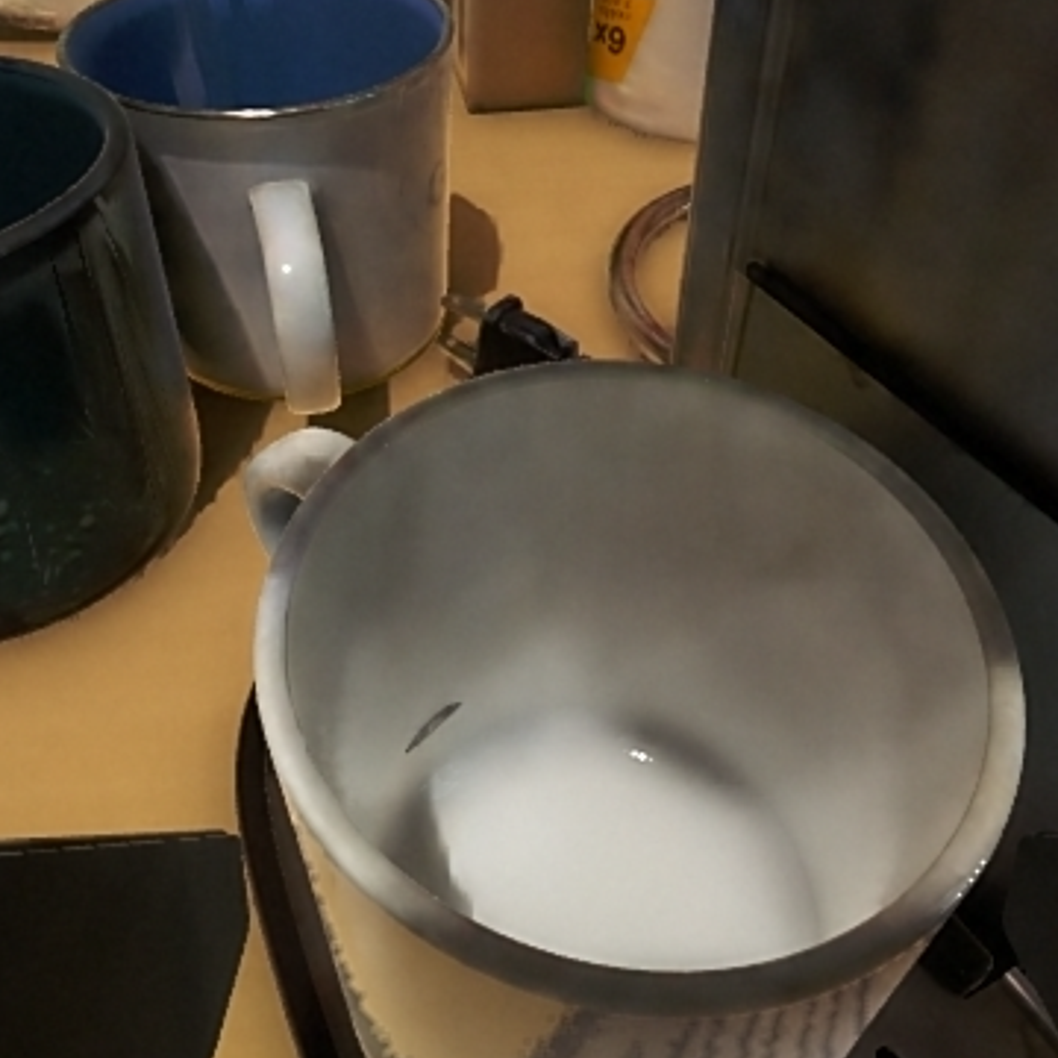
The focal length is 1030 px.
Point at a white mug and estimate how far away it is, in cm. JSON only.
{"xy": [695, 874], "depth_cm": 16.4}
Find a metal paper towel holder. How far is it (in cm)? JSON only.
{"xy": [624, 245], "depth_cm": 32.9}
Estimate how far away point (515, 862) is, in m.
0.17
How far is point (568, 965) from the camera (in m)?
0.08
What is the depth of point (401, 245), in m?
0.26
